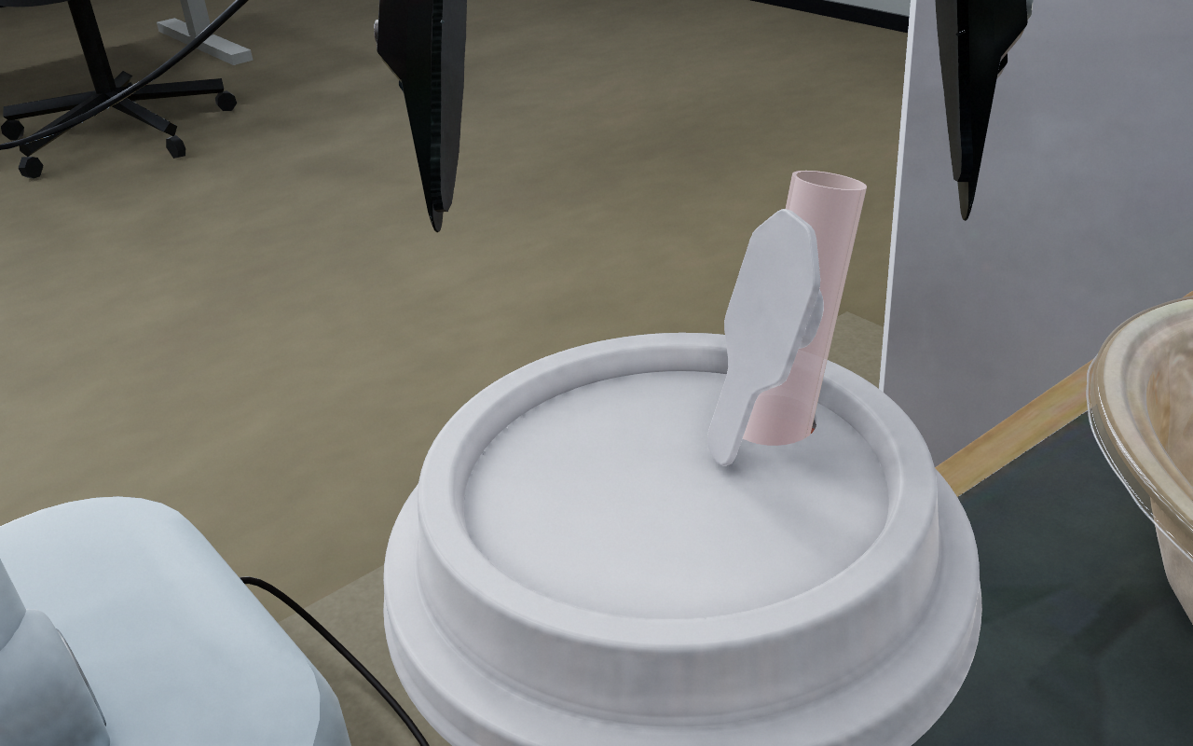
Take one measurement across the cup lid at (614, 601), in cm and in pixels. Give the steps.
Actual size ~ 8.3 cm
Endpoints: (416, 708), (922, 436)
Size in pixels = sqrt((922 - 416)**2 + (708 - 436)**2) = 574 px
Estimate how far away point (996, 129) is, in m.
1.09
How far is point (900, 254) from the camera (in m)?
1.17
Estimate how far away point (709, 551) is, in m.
0.16
